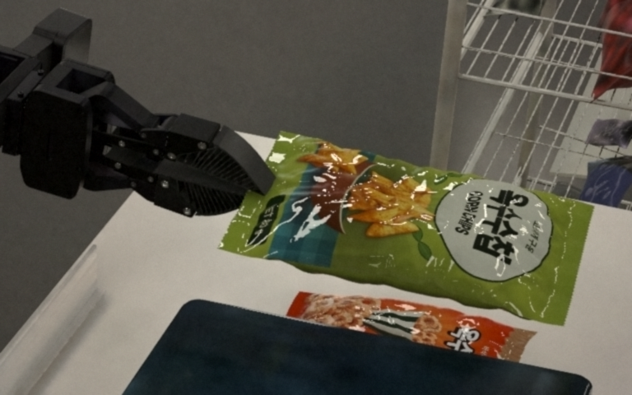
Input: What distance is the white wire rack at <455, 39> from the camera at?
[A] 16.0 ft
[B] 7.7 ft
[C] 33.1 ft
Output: B
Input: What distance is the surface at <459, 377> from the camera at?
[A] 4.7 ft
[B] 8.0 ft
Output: A
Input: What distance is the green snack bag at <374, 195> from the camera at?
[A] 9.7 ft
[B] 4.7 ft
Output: B
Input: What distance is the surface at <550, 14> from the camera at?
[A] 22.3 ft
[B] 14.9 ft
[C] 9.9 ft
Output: C
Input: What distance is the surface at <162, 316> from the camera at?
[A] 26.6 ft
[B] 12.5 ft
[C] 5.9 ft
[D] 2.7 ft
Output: C
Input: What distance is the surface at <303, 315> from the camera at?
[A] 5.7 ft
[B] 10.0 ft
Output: A
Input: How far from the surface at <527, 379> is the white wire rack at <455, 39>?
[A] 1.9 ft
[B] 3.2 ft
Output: B
